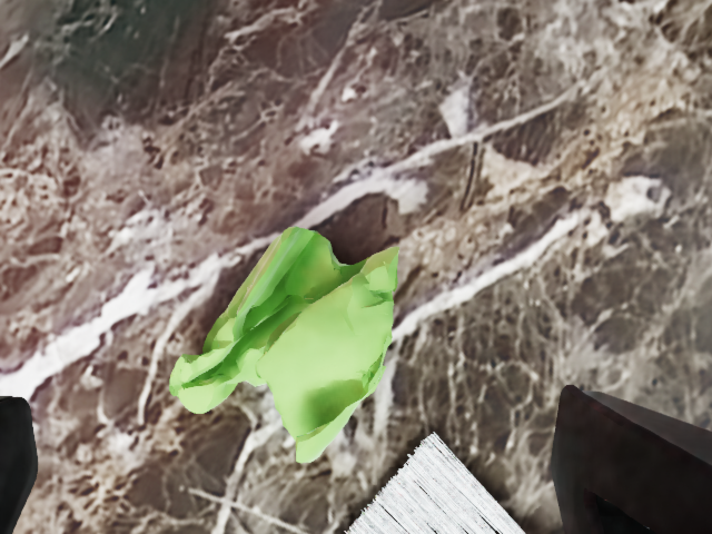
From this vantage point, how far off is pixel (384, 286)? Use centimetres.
About 14 cm

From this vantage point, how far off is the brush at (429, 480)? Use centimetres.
About 16 cm

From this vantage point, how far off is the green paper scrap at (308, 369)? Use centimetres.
About 14 cm

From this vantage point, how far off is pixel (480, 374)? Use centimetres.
About 17 cm

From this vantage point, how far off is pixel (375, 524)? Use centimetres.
About 16 cm

